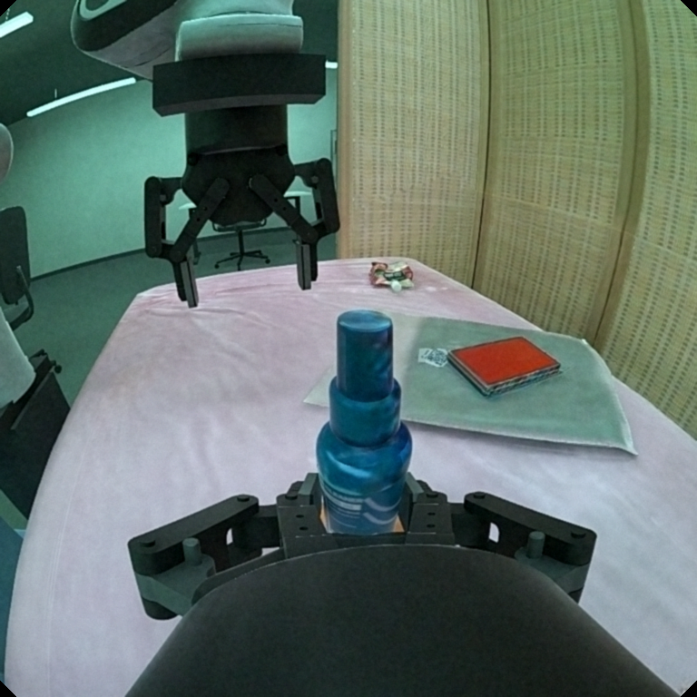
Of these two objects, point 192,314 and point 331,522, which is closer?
point 331,522

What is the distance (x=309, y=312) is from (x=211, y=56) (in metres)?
0.44

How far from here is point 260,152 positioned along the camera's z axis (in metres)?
0.20

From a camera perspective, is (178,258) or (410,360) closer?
(178,258)

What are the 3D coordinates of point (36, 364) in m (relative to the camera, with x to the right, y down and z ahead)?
(-0.479, 0.024, 0.349)

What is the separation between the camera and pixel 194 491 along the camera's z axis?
231 mm

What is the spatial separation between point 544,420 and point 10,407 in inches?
25.02

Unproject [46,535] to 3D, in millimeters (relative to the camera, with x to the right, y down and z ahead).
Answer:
(-252, 156, 162)

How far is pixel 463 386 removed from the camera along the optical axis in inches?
13.33

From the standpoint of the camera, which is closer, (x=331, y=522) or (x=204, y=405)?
(x=331, y=522)

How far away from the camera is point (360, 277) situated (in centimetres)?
70.6

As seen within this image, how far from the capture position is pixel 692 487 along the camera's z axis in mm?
185

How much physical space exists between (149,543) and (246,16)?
0.705 ft

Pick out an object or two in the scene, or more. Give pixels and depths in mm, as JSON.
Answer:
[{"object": "blue spray bottle", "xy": [364, 472], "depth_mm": 120}]

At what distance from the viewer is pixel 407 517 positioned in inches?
5.06

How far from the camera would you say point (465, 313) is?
1.773 feet

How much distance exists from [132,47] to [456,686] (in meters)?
0.31

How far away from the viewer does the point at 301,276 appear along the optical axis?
25.7cm
